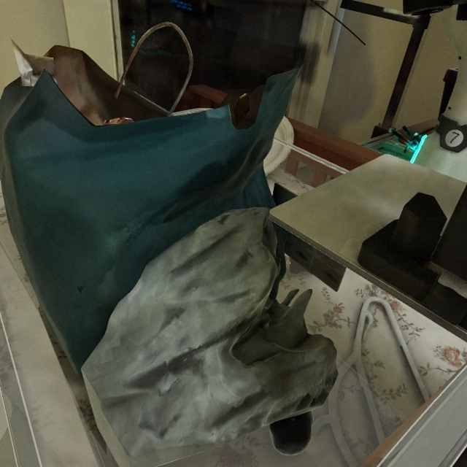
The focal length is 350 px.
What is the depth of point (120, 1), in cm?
104.0
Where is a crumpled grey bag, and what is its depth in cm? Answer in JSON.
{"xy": [225, 379], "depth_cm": 29.8}
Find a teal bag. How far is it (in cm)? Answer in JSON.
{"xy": [131, 184], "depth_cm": 30.5}
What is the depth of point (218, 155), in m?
0.327
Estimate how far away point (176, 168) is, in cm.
31.3
